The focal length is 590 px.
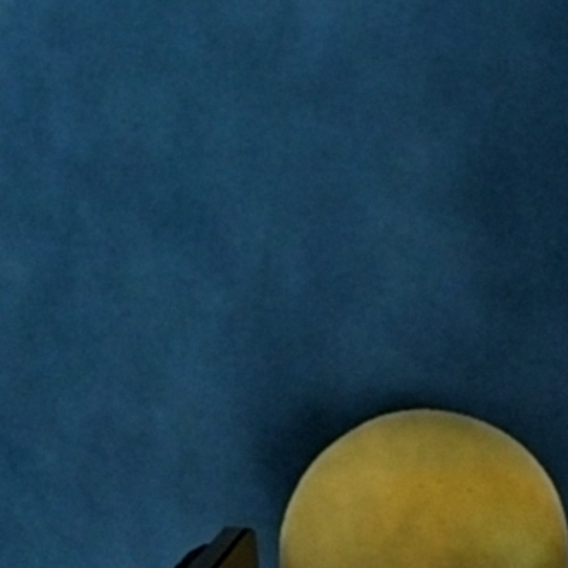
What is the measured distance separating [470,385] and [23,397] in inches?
6.09

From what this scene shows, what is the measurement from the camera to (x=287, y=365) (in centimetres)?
17.1

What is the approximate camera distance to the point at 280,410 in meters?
0.174

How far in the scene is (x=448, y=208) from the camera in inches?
6.07

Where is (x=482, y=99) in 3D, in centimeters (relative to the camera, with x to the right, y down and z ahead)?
(5.1, -5.2, 14.8)

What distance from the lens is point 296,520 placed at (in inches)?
4.86

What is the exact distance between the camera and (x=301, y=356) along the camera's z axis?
0.558 feet

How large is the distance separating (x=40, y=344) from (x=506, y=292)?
0.499 ft

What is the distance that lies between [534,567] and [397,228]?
0.310ft

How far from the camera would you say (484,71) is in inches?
5.78

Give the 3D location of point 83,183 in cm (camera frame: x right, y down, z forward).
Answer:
(-6.5, -3.3, 18.1)

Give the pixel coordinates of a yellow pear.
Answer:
(432, 513)

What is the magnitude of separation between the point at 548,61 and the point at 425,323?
8.2 cm

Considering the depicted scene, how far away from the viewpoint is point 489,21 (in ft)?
0.475

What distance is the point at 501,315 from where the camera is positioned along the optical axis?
15.4cm
